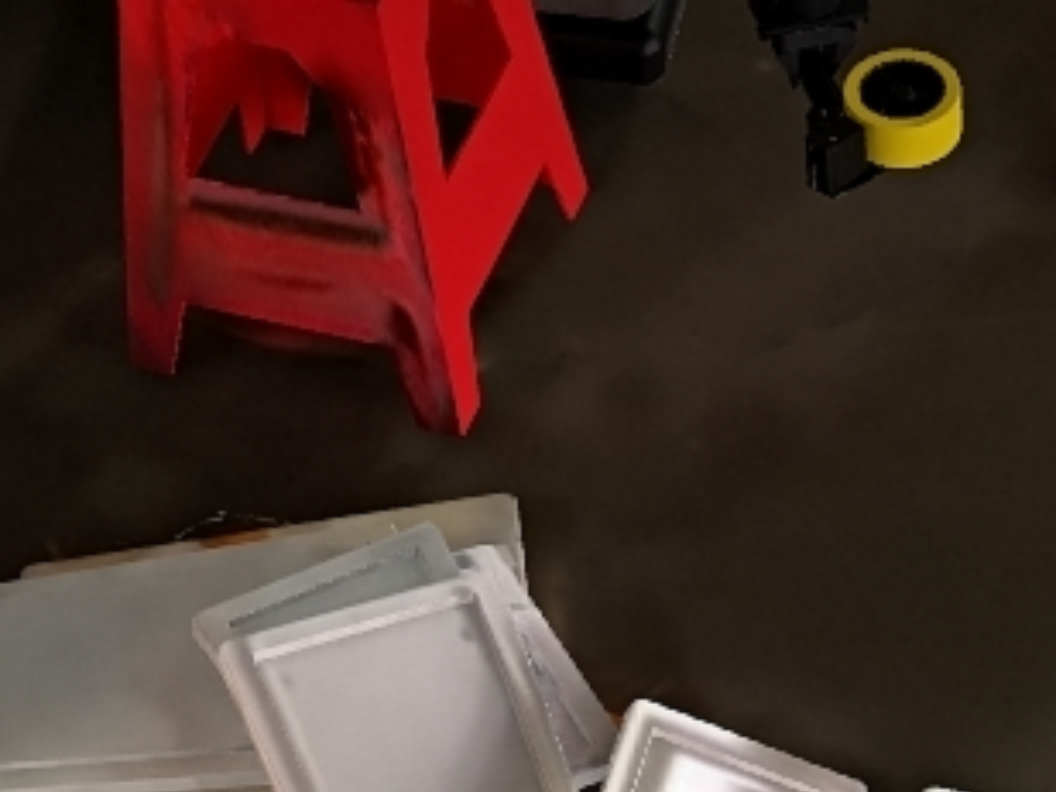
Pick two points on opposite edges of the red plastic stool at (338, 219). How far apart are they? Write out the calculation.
Physical span ≈ 34.7 cm
Opposite edges: (126, 219), (514, 219)
Span in the image = 514 - 126 = 388 px
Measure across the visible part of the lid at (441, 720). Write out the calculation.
Physical span ≈ 25.0 cm
Opposite edges: (274, 788), (538, 682)
Span in the image = √((538 - 274)² + (788 - 682)²) = 284 px
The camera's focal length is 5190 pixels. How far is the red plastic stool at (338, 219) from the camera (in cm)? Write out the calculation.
Distance = focal length · physical span / span in the image = 5190 · 34.7 / 388 = 464.2 cm
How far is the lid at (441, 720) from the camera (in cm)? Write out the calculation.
Distance = focal length · physical span / span in the image = 5190 · 25.0 / 284 = 456.9 cm
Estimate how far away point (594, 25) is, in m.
4.871
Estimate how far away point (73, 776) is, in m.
4.343
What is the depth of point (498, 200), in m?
4.661
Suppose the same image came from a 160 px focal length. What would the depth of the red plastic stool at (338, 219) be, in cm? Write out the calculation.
Distance = focal length · physical span / span in the image = 160 · 34.7 / 388 = 14.3 cm
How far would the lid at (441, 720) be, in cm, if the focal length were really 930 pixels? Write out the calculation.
Distance = focal length · physical span / span in the image = 930 · 25.0 / 284 = 81.9 cm
